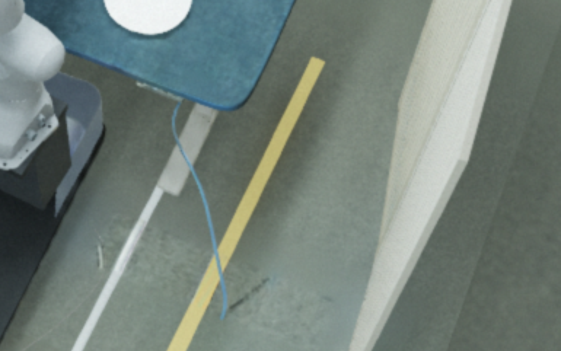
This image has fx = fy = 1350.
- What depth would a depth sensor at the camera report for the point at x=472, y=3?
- Roughly 2.74 m
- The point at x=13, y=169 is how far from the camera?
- Roughly 2.96 m
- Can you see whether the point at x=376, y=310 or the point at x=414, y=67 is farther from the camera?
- The point at x=414, y=67
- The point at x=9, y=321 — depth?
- Roughly 3.42 m
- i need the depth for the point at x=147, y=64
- Roughly 3.13 m
